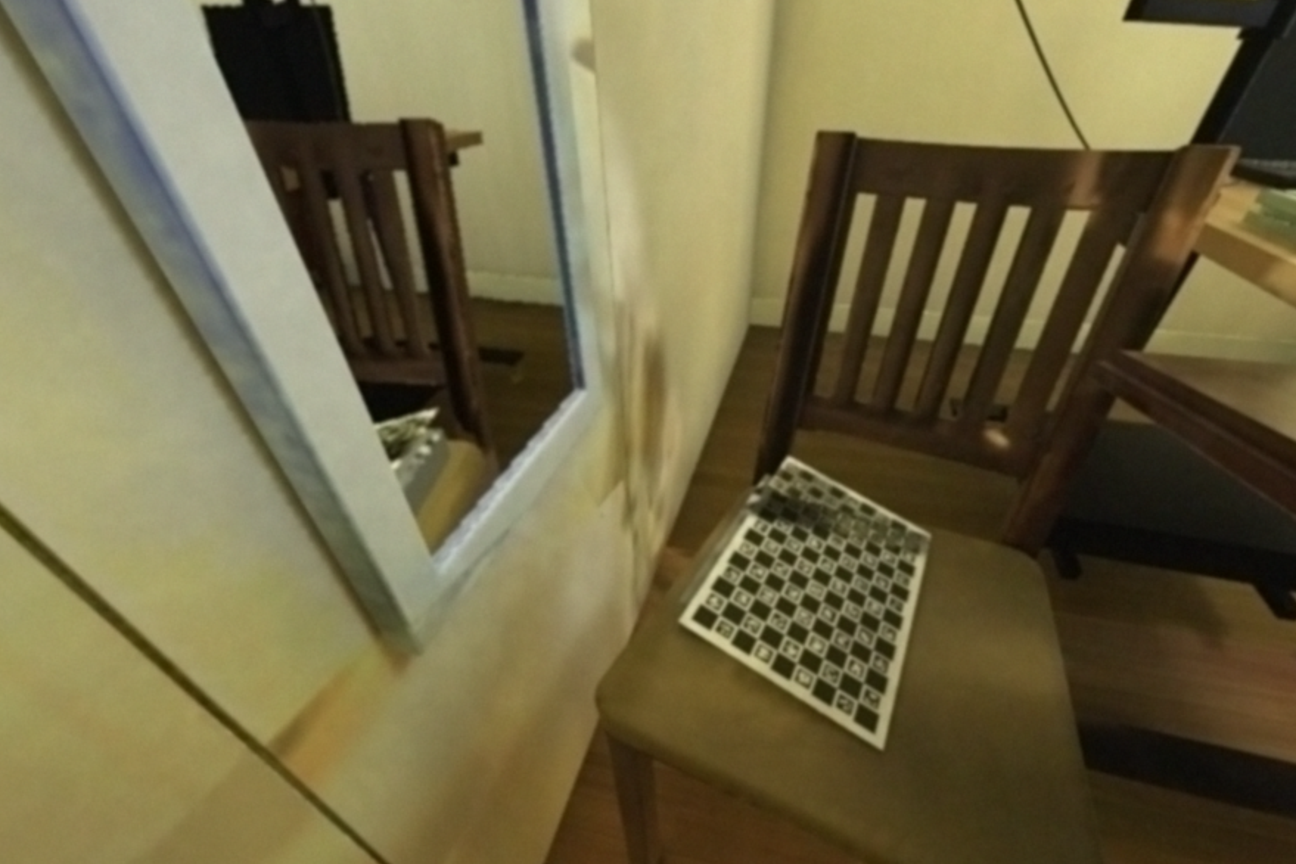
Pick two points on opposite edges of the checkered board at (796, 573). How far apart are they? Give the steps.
Actual size: about 19.3 cm
Opposite edges: (735, 535), (906, 643)
Apparent size = sqrt((906 - 735)^2 + (643 - 535)^2) = 202 px
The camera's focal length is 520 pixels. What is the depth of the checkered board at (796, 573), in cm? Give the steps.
Depth = focal length * actual size / apparent size = 520 * 19.3 / 202 = 49.7 cm
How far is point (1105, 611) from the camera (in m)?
1.141
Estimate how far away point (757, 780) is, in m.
0.399
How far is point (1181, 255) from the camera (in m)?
0.456
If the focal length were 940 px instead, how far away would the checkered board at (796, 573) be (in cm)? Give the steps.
Depth = focal length * actual size / apparent size = 940 * 19.3 / 202 = 89.8 cm
